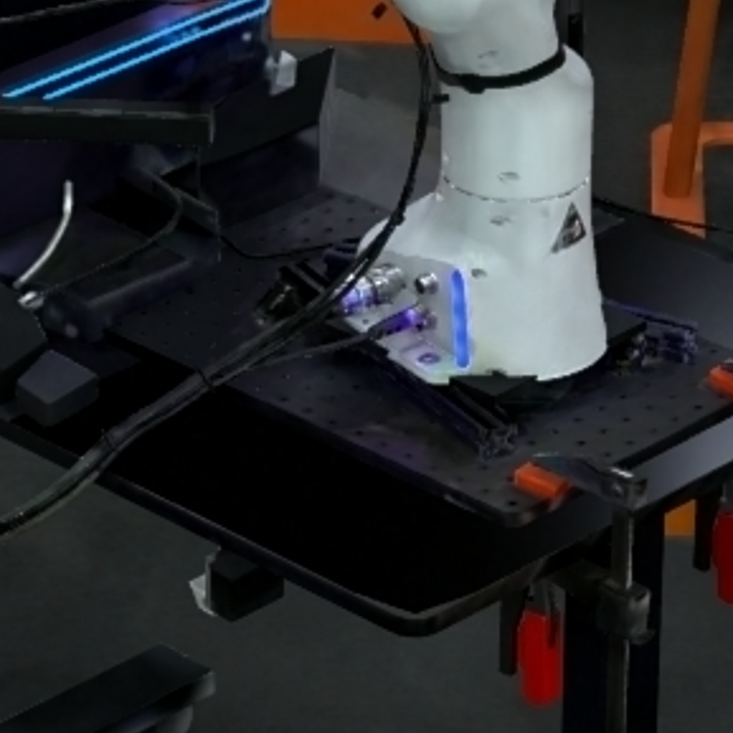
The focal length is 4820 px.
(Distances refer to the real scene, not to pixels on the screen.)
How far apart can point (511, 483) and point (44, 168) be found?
0.55 m

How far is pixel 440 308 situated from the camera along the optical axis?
139.66 inches

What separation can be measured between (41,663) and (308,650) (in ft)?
0.86

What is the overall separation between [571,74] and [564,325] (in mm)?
196

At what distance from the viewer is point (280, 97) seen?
393.1cm

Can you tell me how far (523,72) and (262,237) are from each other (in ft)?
1.46

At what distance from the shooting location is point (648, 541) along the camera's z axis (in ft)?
11.81

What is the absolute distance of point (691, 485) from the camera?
11.442ft

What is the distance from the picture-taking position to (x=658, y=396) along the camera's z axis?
3577mm

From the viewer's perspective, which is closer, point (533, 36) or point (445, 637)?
point (533, 36)

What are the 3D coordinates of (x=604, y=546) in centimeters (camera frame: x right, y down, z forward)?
(17.6, 13.3, 356.5)

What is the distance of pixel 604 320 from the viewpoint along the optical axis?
142.46 inches

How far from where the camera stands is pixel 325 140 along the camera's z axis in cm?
396.7

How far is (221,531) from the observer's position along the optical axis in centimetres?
342.6

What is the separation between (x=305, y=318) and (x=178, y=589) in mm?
1327

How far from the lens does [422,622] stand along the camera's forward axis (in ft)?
10.88

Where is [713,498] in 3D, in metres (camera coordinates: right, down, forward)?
(0.262, 0.099, 3.642)

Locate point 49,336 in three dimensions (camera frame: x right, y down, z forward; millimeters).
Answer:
(-243, -23, 3692)

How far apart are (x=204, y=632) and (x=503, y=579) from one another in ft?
4.67
